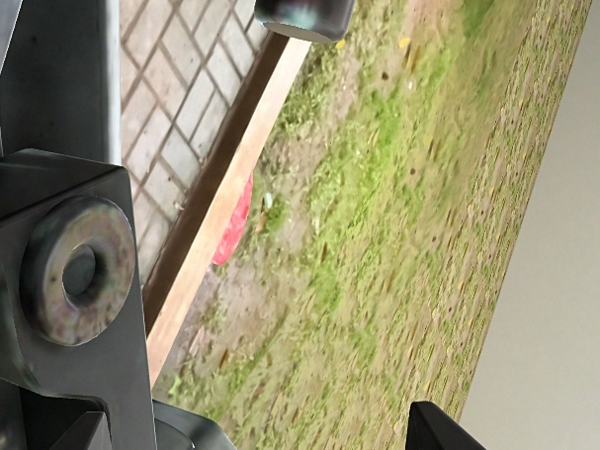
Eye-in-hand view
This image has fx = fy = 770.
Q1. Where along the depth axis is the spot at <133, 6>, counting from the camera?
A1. 1856 mm.

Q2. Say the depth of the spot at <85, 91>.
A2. 378 mm.

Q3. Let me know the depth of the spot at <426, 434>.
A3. 100 mm.

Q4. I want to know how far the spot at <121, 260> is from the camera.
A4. 135 mm.

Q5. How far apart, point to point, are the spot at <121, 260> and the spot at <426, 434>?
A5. 63 mm.

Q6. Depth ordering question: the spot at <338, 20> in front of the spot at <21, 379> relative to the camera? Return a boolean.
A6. False

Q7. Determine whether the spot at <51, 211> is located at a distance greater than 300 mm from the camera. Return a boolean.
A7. False

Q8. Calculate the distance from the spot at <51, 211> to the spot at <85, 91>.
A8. 273 mm.

